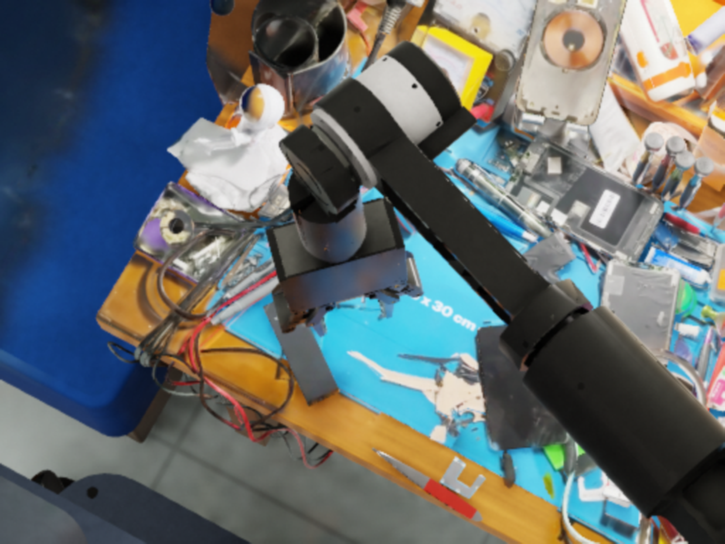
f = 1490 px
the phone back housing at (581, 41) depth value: 1.26 metres.
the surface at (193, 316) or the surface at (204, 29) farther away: The surface at (204, 29).
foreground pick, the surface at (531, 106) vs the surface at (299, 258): The surface at (299, 258).
